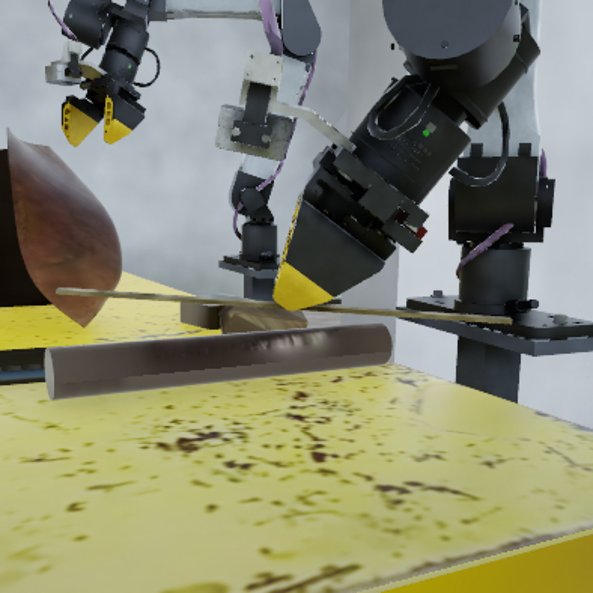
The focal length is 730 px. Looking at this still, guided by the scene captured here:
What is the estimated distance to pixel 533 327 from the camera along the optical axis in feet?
1.96

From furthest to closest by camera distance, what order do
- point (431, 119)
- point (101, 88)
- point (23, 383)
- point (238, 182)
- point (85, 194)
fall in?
point (238, 182) → point (101, 88) → point (85, 194) → point (23, 383) → point (431, 119)

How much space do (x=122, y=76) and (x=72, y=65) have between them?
84 millimetres

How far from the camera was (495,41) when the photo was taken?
0.33 m

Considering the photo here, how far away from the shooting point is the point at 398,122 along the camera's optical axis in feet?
1.34

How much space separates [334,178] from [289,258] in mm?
51

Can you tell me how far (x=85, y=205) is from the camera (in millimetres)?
650

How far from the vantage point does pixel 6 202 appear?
0.78 meters

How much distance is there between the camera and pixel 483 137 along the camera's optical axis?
0.63 meters

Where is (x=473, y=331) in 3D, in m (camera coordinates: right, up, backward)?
(0.158, -0.033, -0.659)

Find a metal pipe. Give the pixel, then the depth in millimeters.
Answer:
[160, 358], 419 millimeters

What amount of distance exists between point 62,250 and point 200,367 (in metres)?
0.23

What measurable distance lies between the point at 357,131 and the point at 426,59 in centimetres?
9.4

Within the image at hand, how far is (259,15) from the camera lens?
1.20 metres

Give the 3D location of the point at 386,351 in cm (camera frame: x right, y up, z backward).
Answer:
(6.0, -3.8, -49.4)

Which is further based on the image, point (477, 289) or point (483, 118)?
point (477, 289)

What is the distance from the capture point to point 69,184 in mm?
663

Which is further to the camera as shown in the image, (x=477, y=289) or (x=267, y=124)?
(x=477, y=289)
